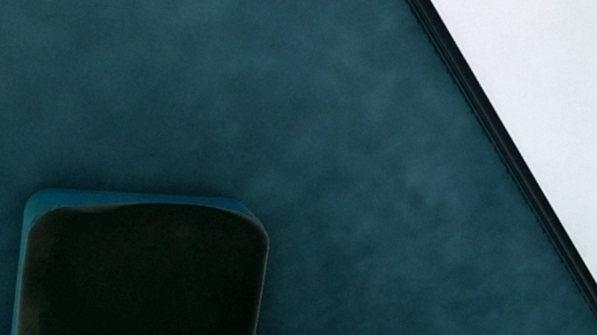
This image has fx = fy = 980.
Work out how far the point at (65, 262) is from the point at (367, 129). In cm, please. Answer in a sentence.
The point at (65, 262) and the point at (367, 129) sit about 8.3 cm from each other.
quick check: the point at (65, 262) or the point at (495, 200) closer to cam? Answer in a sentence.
Of the point at (65, 262) and the point at (495, 200), the shallower in depth is the point at (65, 262).
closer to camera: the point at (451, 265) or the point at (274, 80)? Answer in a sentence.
From the camera's viewpoint, the closer of the point at (451, 265) and the point at (274, 80) is the point at (274, 80).
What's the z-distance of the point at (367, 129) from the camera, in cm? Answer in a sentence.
Along the camera's viewing axis, the point at (367, 129) is 24.1 cm out.
